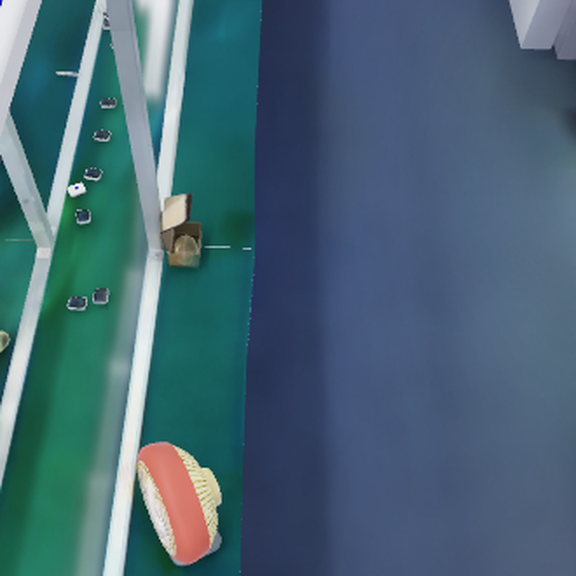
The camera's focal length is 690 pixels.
(1) Roughly how far is the coral desk fan at x=173, y=475 from the green conveyor belt at x=82, y=374 in the actual scene?
Solution: 0.52 metres.
(2) How much is the distance from pixel x=360, y=484 to the brown container at x=187, y=238?
Solution: 1.06 metres.
(3) How much distance lies between pixel x=54, y=126 and pixel x=65, y=301, point to point?
Solution: 0.67 metres.
(4) So how far is pixel x=452, y=491 from pixel x=229, y=51?
Solution: 1.66 metres.
(5) Is it more than 5.4 metres from the camera to pixel x=452, y=491? Return a boolean.
Solution: False
(6) Q: distance between pixel x=362, y=454 and pixel x=189, y=569?
Solution: 1.09 metres.
